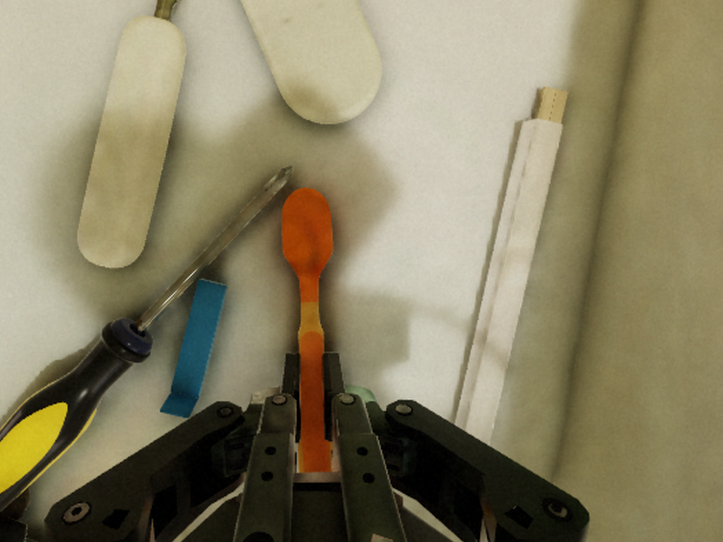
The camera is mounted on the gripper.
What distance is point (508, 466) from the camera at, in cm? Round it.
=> I'd say 11 centimeters.
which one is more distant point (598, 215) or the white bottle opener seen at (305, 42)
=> Point (598, 215), I'd say.
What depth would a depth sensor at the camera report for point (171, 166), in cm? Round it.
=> I'd say 17 centimeters.
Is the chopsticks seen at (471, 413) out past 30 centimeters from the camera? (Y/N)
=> N
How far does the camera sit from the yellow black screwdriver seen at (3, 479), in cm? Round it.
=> 14 centimeters, roughly.
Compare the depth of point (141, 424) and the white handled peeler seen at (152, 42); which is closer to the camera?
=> Pretty sure it's the white handled peeler seen at (152, 42).
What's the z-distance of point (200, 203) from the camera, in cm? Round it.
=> About 17 centimeters.
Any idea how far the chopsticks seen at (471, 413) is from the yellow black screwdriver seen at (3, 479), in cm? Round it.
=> I'd say 20 centimeters.
